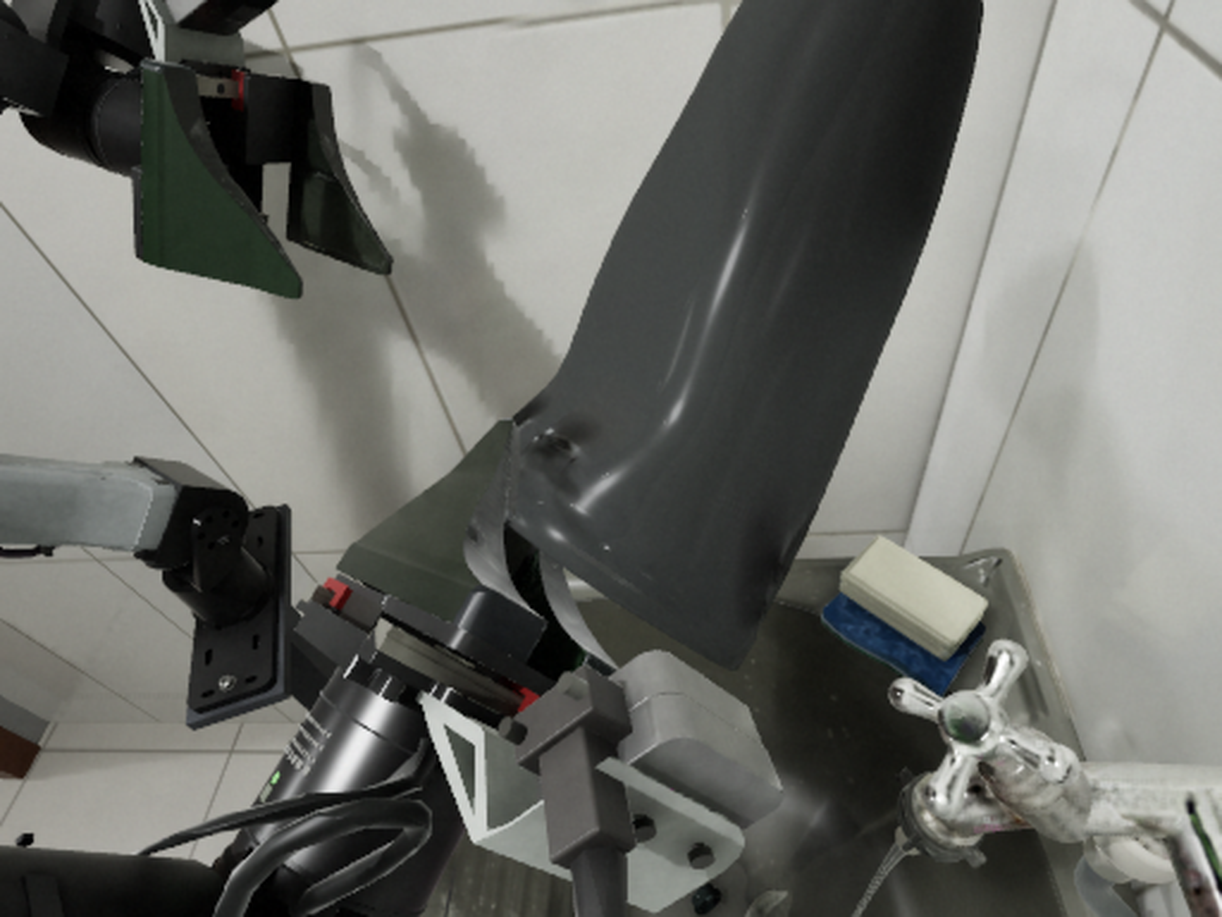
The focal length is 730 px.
The dark grey hollow container has a depth from the camera of 22.9 cm.
Looking at the tap handle and the soap bar, what sits nearer the lens is the tap handle.
